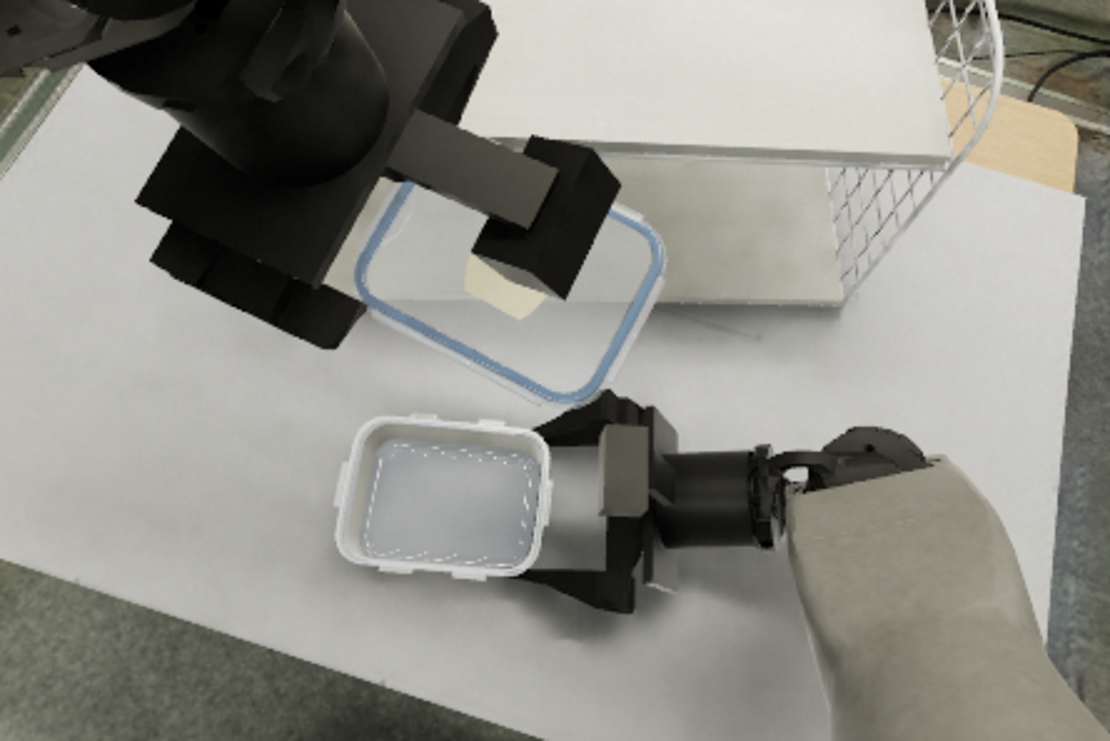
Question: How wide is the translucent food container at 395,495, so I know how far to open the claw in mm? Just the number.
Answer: 91

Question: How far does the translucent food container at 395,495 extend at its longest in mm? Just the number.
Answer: 130

